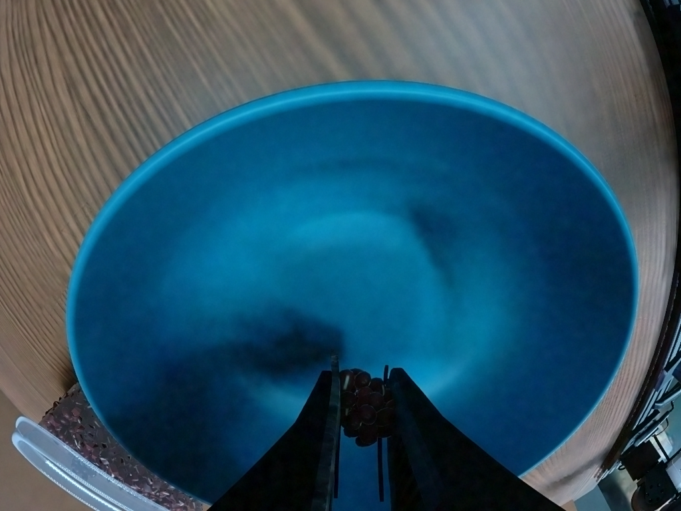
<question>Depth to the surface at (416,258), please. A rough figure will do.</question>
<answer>approx. 4 in</answer>
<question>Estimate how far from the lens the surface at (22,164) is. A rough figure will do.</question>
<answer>approx. 3 in</answer>
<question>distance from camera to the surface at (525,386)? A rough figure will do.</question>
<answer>approx. 4 in</answer>
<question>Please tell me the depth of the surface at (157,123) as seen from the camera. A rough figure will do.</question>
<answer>approx. 4 in</answer>
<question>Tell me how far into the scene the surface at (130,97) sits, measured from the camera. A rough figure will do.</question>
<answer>approx. 3 in</answer>
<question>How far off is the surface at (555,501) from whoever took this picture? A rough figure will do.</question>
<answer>approx. 16 in</answer>
